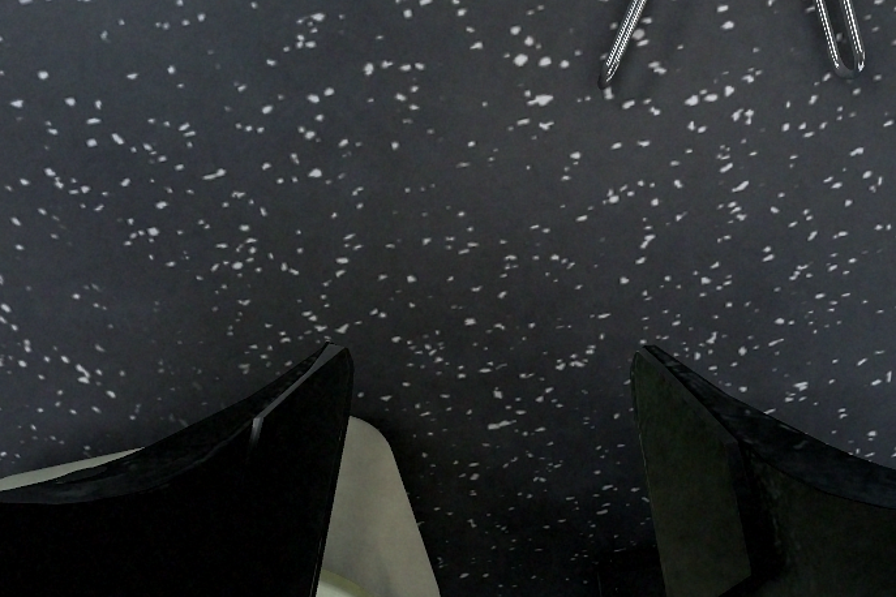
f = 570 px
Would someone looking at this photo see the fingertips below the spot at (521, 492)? No.
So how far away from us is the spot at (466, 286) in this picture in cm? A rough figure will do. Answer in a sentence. It's roughly 29 cm from the lens.
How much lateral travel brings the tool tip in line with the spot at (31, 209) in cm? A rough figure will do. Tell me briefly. Looks like 22 cm left.
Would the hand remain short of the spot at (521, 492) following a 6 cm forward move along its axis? no
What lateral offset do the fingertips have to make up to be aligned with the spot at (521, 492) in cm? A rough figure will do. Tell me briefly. 2 cm right, more or less.
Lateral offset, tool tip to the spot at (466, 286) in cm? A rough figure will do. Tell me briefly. About 1 cm left, I think.
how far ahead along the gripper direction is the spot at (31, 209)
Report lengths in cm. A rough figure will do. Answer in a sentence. I'd say 12 cm.
